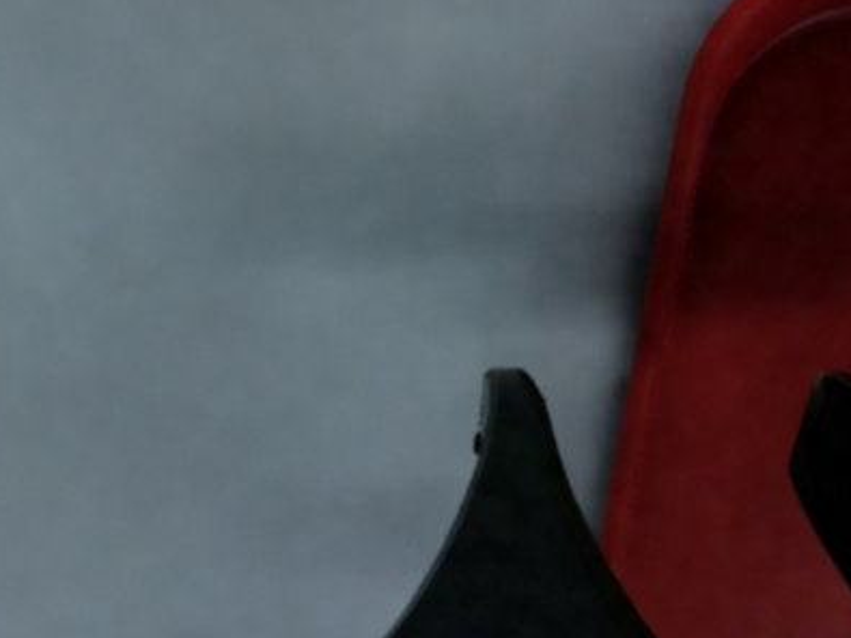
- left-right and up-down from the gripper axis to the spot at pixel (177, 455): left: 0.088 meters, down: 0.025 meters
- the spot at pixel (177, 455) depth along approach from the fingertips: 0.019 meters
